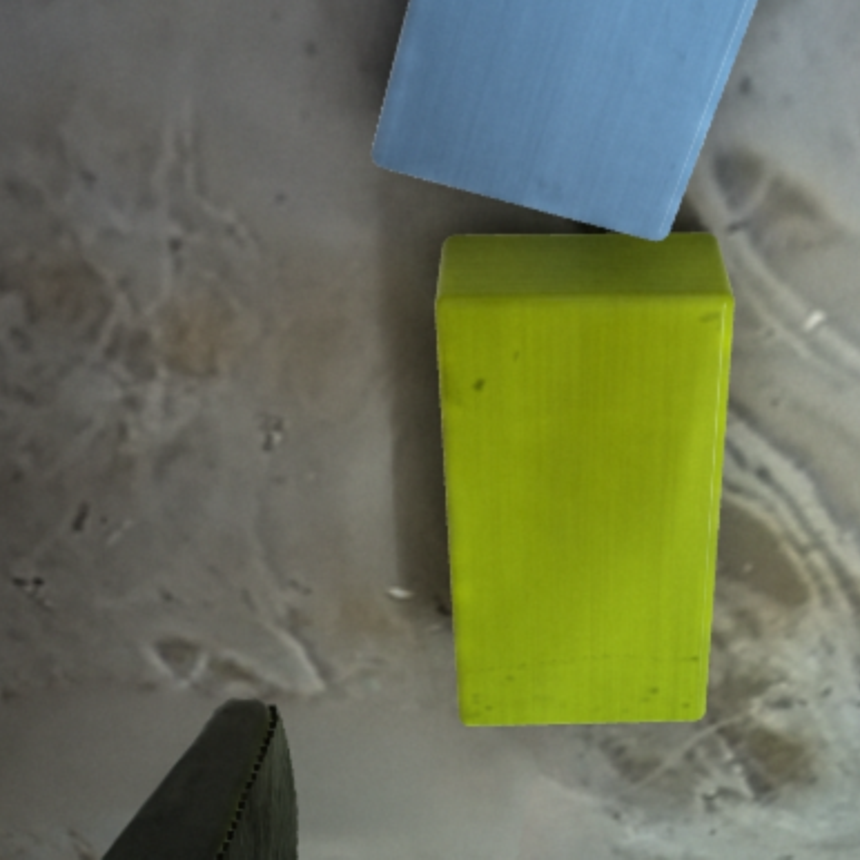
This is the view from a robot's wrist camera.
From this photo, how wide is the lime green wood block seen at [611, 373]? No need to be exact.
1 inch.
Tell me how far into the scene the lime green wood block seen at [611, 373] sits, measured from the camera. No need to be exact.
5 inches.
